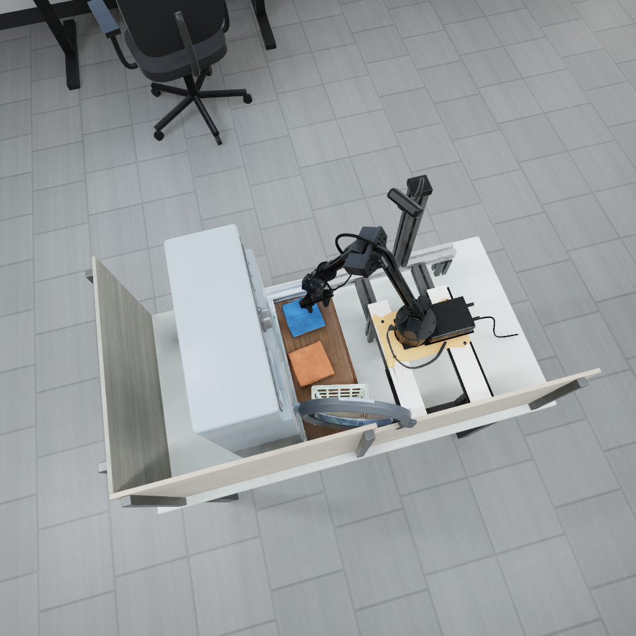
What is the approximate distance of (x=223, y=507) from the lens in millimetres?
1925

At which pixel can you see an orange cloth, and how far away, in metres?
(310,358), 1.256 metres

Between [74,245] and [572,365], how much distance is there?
2.62m

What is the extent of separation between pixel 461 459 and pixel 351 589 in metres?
0.70

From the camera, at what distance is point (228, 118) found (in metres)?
2.77

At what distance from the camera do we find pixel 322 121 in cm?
274.4

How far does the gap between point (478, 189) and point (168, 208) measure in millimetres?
1744

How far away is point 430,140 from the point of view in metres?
2.66

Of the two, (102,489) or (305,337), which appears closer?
(305,337)

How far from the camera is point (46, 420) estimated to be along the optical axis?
6.852 feet

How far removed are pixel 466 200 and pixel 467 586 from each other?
6.122ft

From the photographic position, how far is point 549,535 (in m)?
1.85

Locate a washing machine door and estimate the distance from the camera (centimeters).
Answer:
[352,415], 101.8 centimeters

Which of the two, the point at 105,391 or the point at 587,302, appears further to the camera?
the point at 587,302

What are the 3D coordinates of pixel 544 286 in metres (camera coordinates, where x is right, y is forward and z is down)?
(1.148, 2.281, -0.162)

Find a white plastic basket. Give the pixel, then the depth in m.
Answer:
(313, 390), 1.172 m

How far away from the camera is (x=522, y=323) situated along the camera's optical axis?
7.244 feet

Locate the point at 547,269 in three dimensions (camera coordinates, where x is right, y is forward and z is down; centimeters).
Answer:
(118.2, 231.7, -25.1)

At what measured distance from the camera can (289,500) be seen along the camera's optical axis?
1929 millimetres

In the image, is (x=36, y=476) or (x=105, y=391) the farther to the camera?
(x=36, y=476)
